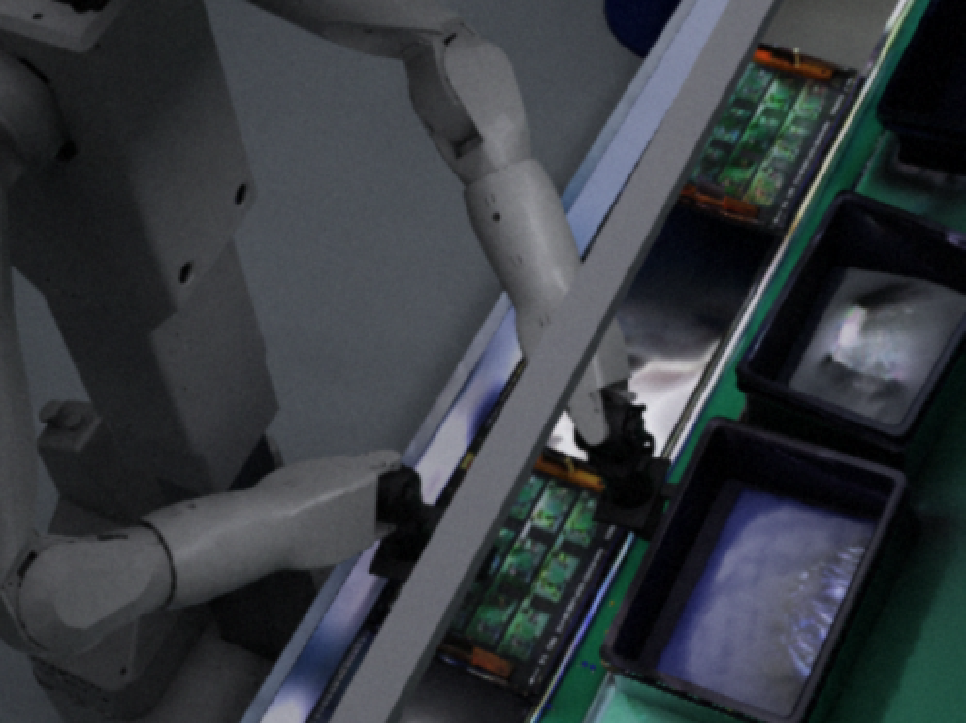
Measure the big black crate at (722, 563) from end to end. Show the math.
Real size: about 32.1 cm
Edge pixels: (697, 722), (827, 447)
Apparent size = sqrt((827 - 697)^2 + (722 - 447)^2) = 304 px
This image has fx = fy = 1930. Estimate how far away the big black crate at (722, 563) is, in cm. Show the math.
Depth = focal length * real size / apparent size = 1930 * 32.1 / 304 = 203.8 cm
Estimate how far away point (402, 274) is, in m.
3.697
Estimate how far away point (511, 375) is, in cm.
257.3
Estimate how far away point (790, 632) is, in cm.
200.9
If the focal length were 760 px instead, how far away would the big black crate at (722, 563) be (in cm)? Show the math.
Depth = focal length * real size / apparent size = 760 * 32.1 / 304 = 80.2 cm
